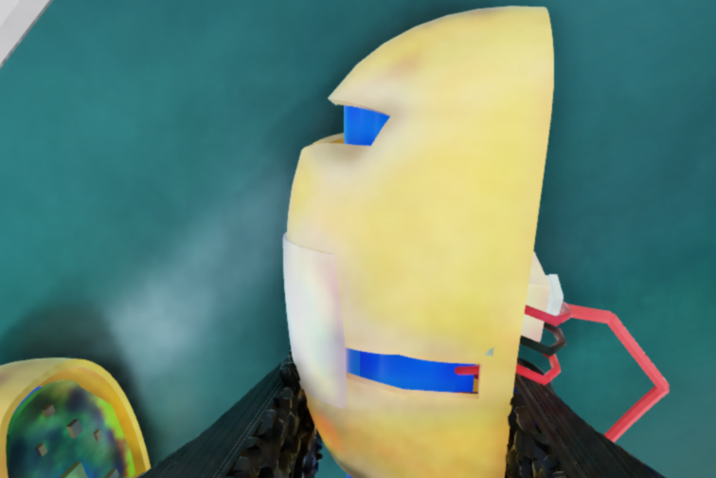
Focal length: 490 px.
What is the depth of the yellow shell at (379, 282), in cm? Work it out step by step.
True size ≈ 4.0 cm
Endpoints: (285, 289), (543, 270)
Size in the image = sqrt((543 - 285)^2 + (289 - 270)^2) = 259 px
Distance = focal length * true size / size in the image = 490 * 4.0 / 259 = 7.6 cm
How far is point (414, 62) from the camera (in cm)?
6.0
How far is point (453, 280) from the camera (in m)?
0.065
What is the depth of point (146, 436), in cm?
11.7
